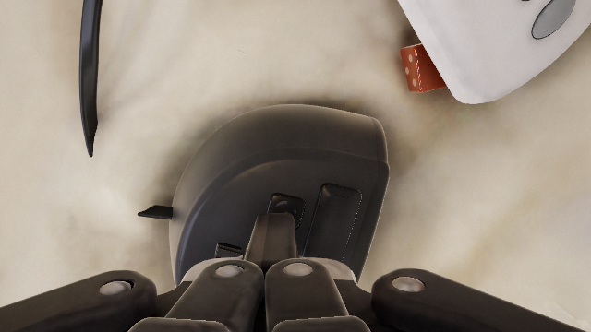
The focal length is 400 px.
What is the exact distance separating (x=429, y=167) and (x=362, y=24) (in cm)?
5.7

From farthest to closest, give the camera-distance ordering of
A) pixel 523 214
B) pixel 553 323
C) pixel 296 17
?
1. pixel 523 214
2. pixel 296 17
3. pixel 553 323

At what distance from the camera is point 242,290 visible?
64 mm

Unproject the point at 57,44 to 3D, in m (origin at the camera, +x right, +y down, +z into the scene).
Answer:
(-0.081, -0.041, 0.135)

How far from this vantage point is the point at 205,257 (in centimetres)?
12.6

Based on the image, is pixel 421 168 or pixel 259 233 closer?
pixel 259 233

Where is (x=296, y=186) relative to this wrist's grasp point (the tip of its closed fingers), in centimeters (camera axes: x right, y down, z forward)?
(0.6, -1.7, 0.1)

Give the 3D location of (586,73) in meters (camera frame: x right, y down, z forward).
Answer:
(0.102, -0.033, 0.140)

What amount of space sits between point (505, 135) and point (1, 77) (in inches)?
7.09

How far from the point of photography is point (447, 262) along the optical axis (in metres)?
0.160

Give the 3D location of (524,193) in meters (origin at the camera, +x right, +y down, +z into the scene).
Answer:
(0.087, 0.010, 0.151)

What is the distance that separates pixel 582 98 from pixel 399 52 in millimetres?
67

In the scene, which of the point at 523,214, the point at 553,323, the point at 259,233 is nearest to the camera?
the point at 553,323

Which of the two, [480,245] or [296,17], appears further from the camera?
[480,245]

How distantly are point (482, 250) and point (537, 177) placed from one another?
35mm

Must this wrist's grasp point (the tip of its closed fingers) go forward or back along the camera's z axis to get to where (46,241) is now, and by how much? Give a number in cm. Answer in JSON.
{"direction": "forward", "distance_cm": 2.6}

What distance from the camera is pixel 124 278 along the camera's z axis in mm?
69

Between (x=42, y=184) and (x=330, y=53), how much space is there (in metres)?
0.110

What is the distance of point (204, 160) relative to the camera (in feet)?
0.433

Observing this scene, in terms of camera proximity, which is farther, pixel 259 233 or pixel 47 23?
pixel 47 23

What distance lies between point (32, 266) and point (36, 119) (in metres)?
0.055

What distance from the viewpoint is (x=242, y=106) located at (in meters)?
0.142

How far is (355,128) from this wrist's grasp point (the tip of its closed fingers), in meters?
0.045

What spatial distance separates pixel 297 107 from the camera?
5.38 inches

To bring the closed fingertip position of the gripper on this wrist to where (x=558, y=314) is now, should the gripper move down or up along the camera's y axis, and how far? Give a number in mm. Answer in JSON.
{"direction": "down", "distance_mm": 36}

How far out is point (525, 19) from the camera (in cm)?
11.2

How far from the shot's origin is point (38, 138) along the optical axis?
136mm
